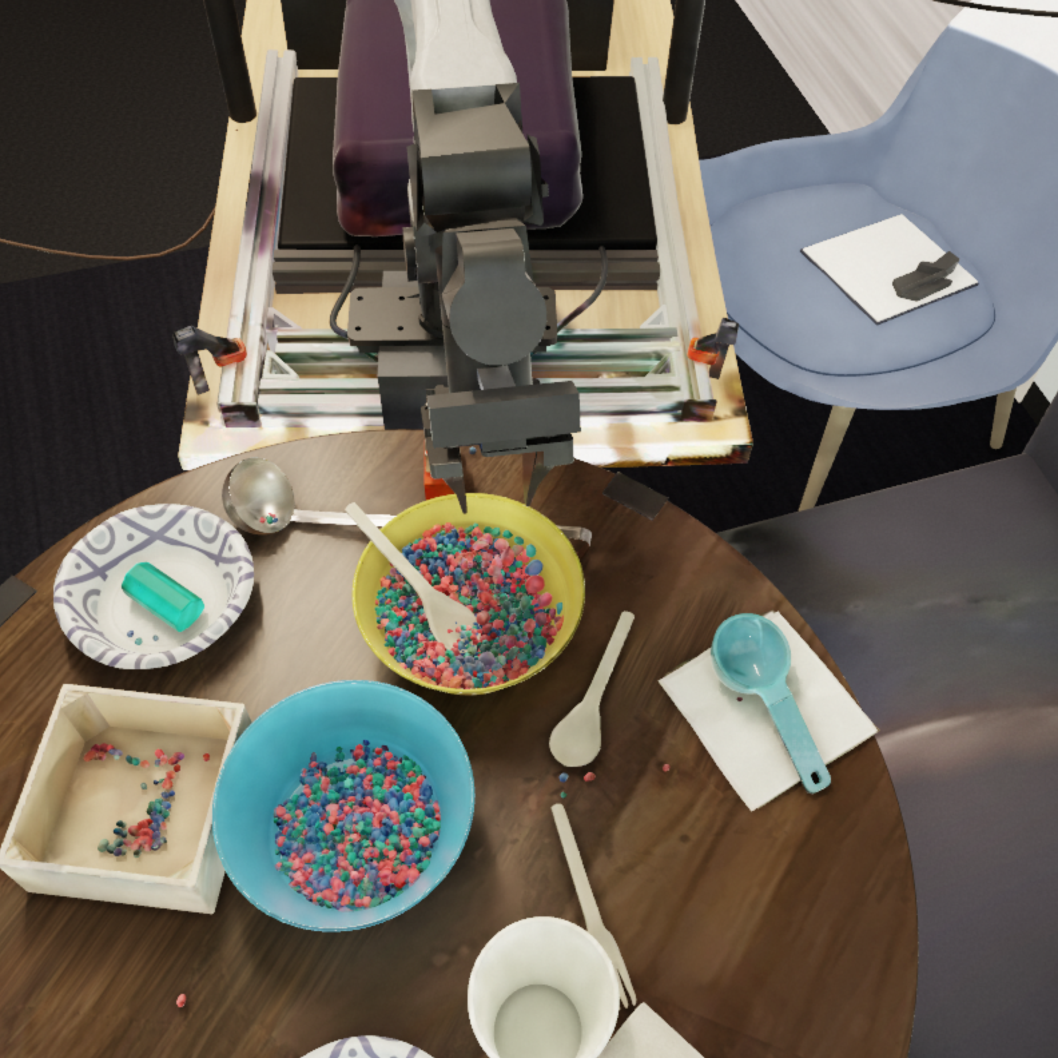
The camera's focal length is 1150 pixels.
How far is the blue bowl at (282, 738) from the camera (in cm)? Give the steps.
Physical size ≈ 17.5 cm
Edge pixels: (212, 805), (473, 805)
Size in the image = 473 - 212 = 261 px
Depth = focal length * physical size / size in the image = 1150 * 17.5 / 261 = 77.1 cm
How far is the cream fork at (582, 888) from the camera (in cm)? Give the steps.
Physical size ≈ 14.4 cm
Edge pixels: (551, 807), (627, 1003)
Size in the image = sqrt((627 - 551)^2 + (1003 - 807)^2) = 210 px
Depth = focal length * physical size / size in the image = 1150 * 14.4 / 210 = 78.9 cm
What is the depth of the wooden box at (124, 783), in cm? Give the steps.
Physical size ≈ 14.2 cm
Edge pixels: (110, 901), (135, 692)
Size in the image = sqrt((135 - 110)^2 + (901 - 692)^2) = 210 px
Depth = focal length * physical size / size in the image = 1150 * 14.2 / 210 = 77.8 cm
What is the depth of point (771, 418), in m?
2.43
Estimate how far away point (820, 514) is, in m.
1.83
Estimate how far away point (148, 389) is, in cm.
238.9
